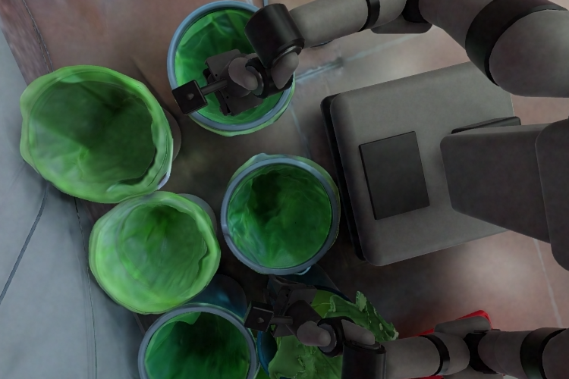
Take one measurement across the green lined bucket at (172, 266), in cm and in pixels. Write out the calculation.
Actual span ≈ 28.2 cm
Opposite edges: (92, 273), (216, 233)
Apparent span = √((216 - 92)² + (273 - 233)²) = 130 px
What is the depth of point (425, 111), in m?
0.851
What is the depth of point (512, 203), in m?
0.532
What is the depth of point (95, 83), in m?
0.687
